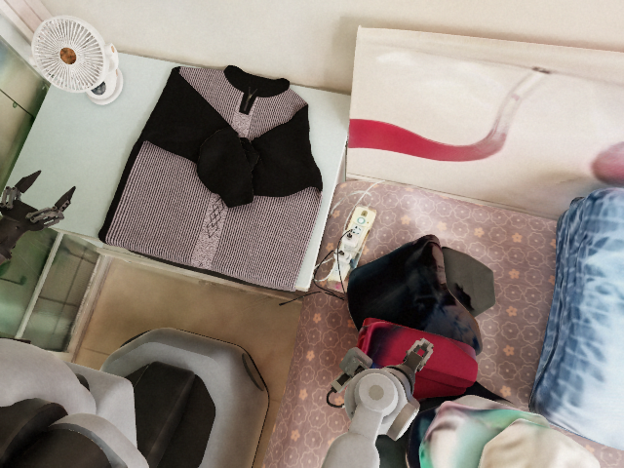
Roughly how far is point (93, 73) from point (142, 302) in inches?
36.52

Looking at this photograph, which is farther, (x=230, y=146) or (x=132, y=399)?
(x=230, y=146)

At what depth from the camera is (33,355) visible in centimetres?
63.1

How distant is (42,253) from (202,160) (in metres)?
0.69

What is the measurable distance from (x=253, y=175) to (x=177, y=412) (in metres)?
0.70

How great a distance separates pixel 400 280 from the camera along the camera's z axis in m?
1.23

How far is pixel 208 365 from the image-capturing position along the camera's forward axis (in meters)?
1.44

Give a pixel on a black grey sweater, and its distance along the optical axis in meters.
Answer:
(222,193), 1.134 meters

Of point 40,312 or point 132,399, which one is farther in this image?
point 40,312

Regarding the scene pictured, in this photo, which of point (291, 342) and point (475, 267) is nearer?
point (475, 267)

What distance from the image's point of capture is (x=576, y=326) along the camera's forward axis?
1053 mm

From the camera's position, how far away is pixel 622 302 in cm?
103.8

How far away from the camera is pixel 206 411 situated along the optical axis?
4.583 ft

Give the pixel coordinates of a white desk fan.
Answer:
[102, 74]

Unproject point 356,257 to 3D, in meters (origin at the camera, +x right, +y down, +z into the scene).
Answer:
(0.116, 0.063, 1.273)

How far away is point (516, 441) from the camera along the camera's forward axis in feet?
3.10

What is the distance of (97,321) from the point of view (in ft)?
5.89

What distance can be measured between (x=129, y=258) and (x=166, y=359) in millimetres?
372

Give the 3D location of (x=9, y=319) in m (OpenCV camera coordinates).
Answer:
(-0.877, 0.247, 1.404)
